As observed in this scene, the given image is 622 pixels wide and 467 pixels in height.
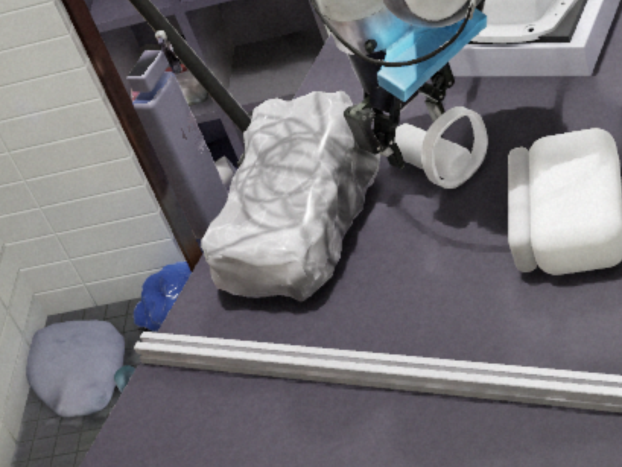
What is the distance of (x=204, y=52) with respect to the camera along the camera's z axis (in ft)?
8.994

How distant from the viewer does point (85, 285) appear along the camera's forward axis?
309.5cm

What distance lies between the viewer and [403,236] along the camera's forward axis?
1650 millimetres

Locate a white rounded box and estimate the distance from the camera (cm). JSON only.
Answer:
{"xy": [546, 225], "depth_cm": 149.3}

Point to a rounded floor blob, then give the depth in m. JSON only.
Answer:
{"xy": [79, 355], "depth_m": 2.961}

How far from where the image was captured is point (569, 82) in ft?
5.781

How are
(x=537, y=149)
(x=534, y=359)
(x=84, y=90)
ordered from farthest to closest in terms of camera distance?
(x=84, y=90)
(x=537, y=149)
(x=534, y=359)

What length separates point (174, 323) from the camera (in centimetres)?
166.0

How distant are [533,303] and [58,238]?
65.84 inches

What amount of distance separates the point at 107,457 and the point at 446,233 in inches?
17.46

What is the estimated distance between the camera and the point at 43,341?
9.972 feet

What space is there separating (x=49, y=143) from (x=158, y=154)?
1.223m

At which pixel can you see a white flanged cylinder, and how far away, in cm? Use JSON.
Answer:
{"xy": [422, 151], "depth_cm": 164.1}

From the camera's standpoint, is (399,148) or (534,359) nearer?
(534,359)

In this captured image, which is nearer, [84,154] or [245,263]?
[245,263]

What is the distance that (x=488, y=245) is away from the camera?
1.596m

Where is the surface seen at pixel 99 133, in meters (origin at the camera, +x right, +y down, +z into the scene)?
(-0.406, -0.193, 2.818)

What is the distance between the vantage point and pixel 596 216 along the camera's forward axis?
4.856 ft

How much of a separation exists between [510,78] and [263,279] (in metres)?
0.434

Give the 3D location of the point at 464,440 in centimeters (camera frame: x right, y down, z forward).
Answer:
(14.8, 19.9, 140.7)
